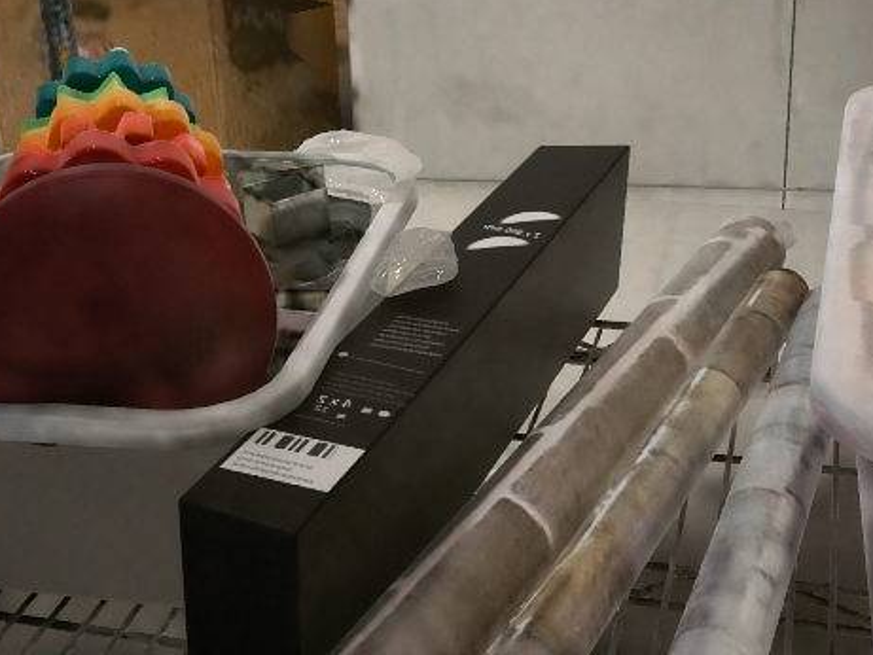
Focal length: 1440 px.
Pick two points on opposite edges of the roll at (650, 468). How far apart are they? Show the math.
True size ~ 3.5 cm
Opposite edges: (630, 454), (688, 495)
Apparent size = sqrt((688 - 630)**2 + (495 - 454)**2) = 71 px
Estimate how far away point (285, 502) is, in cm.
60.4
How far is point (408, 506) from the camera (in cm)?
70.2
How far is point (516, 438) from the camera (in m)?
0.887
